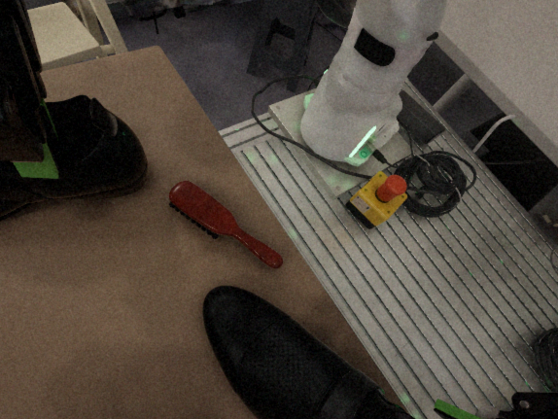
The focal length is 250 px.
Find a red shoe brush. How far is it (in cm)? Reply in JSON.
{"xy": [223, 223], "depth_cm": 27.7}
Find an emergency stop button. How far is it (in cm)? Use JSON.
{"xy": [370, 204], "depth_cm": 45.1}
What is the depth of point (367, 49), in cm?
32.5
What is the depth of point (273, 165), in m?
0.51
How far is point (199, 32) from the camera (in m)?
1.62
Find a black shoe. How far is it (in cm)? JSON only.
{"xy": [264, 352], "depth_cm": 22.7}
